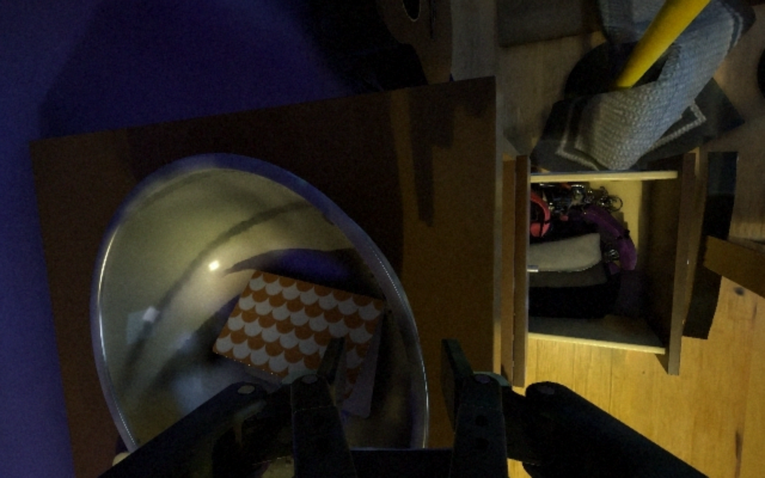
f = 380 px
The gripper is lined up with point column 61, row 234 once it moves 289mm left and 32mm up.
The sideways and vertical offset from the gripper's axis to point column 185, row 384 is 127mm left and 48mm down.
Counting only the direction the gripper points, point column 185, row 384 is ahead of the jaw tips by 63mm.
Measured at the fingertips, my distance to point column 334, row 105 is 141mm.
